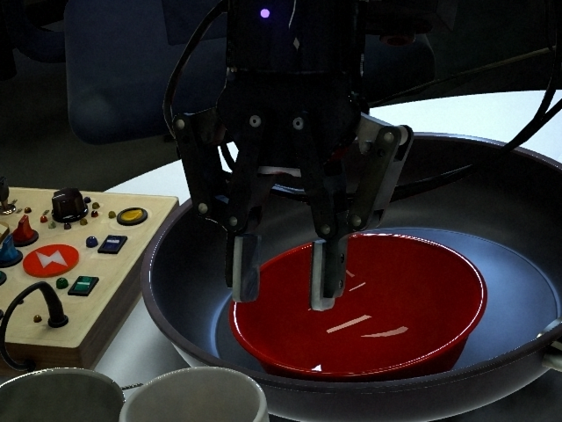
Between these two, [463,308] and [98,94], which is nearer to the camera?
[463,308]

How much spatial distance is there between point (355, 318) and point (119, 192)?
0.289 meters

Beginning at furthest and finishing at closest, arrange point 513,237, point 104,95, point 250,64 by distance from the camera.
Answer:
point 104,95 → point 513,237 → point 250,64

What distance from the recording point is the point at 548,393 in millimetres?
1185

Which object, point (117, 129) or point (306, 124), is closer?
point (306, 124)

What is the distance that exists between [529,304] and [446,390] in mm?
165

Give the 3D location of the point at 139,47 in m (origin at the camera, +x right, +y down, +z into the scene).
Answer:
(-0.181, -0.207, 2.420)

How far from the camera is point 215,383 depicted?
3.558 ft

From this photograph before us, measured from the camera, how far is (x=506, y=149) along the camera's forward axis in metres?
1.137

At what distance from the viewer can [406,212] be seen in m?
1.373

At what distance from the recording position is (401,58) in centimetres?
233.4

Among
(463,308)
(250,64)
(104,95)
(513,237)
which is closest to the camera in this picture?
(250,64)

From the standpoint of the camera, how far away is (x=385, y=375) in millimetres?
1128

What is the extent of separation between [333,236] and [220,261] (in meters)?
0.328

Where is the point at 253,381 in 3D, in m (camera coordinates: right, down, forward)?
(-0.015, 0.096, 1.064)

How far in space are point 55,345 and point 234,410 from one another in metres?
0.197

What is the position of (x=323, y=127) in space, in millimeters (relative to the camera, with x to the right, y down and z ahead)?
(23, -45, 1011)

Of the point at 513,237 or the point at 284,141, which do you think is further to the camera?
the point at 513,237

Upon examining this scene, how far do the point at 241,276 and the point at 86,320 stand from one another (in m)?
0.255

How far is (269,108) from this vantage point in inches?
40.31

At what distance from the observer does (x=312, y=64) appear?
99.2 cm

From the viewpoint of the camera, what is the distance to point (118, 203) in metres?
1.397

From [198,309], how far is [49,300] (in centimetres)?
10.6
